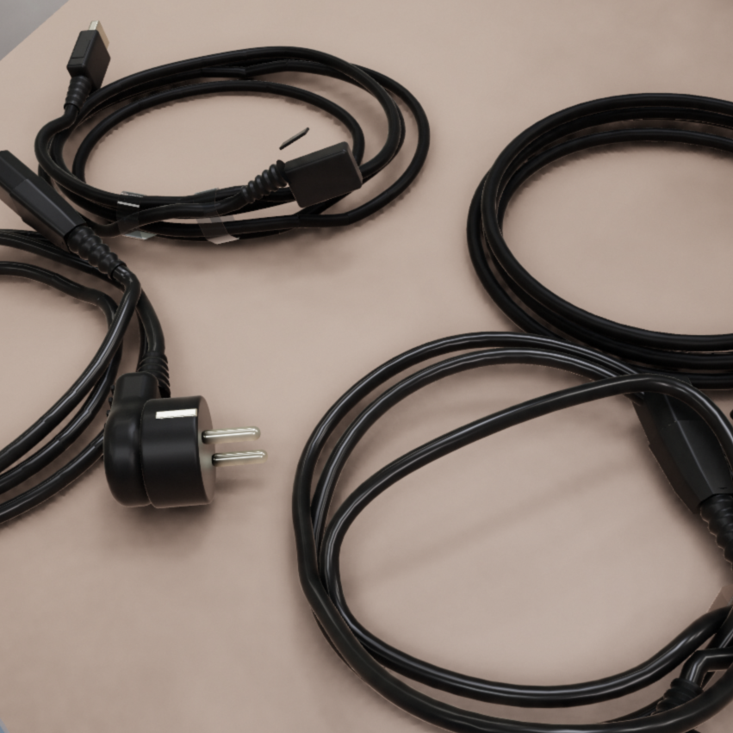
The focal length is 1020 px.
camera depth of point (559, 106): 50cm
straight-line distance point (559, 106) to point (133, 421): 28cm
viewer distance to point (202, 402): 34cm
